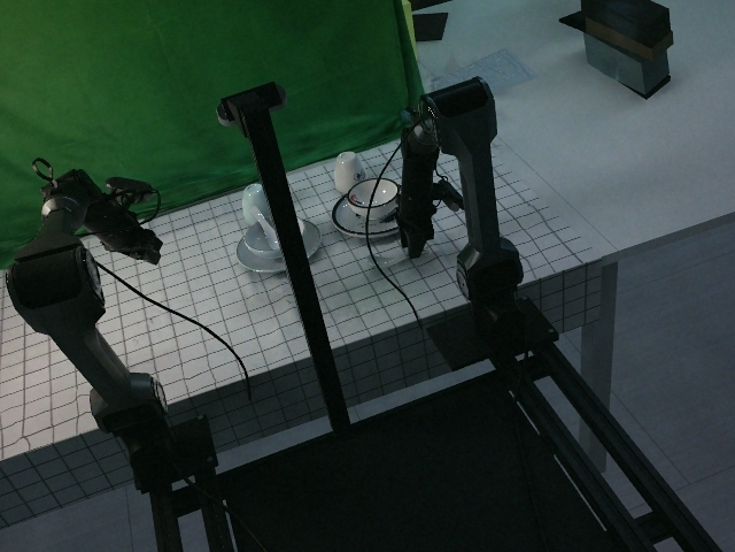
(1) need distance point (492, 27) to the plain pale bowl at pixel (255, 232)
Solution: around 1.13 m
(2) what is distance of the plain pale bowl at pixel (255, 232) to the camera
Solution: around 1.61 m
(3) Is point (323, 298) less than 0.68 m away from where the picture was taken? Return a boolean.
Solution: false
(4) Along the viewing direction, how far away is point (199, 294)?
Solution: around 1.54 m
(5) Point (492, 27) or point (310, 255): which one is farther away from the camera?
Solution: point (492, 27)
